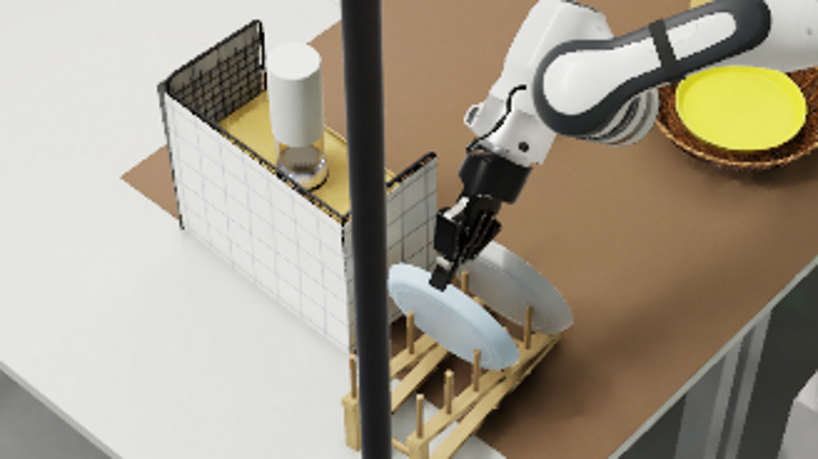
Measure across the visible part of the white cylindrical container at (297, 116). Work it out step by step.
True size ~ 6.2 cm
Endpoints: (272, 119), (323, 115)
Size in the image = sqrt((323 - 272)**2 + (119 - 115)**2) = 51 px
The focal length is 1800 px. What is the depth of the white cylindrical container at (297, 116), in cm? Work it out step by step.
Depth = focal length * true size / size in the image = 1800 * 6.2 / 51 = 218.8 cm
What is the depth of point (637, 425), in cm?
225.6
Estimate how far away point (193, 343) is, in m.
2.30
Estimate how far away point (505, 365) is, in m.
2.14
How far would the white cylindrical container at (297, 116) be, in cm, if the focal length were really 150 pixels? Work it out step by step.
Depth = focal length * true size / size in the image = 150 * 6.2 / 51 = 18.2 cm
